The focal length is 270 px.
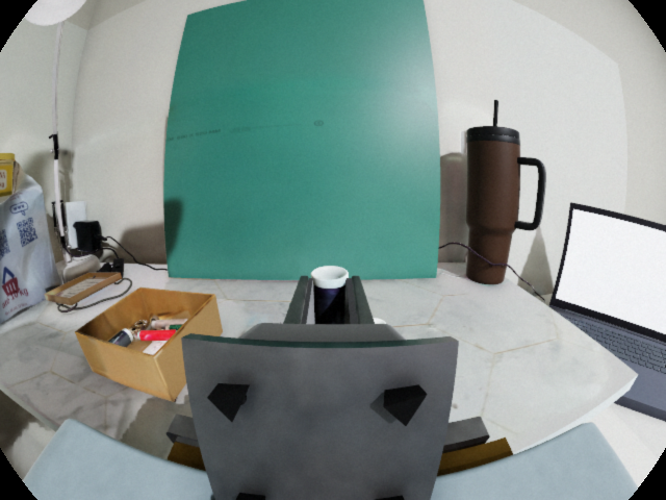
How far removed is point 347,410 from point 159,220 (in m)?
0.623

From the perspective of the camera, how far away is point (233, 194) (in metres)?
0.435

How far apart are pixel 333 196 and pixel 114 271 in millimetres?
478

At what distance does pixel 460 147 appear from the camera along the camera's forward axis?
47.5 centimetres

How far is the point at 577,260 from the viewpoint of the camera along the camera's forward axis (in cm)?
40.0

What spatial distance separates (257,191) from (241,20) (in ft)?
1.237

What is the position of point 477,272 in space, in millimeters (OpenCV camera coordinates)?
(254, 39, 423)

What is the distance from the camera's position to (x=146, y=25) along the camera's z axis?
0.369 metres

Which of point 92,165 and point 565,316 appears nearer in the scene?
point 565,316

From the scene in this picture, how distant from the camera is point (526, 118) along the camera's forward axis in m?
0.451

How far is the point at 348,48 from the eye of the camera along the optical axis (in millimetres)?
396

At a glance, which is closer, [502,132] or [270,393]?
[270,393]

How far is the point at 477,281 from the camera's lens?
0.426 meters

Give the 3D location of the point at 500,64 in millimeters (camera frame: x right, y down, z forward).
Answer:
(379, -421, 417)

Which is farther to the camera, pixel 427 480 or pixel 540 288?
pixel 540 288

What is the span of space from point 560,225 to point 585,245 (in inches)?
6.12

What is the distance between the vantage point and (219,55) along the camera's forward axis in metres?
0.395
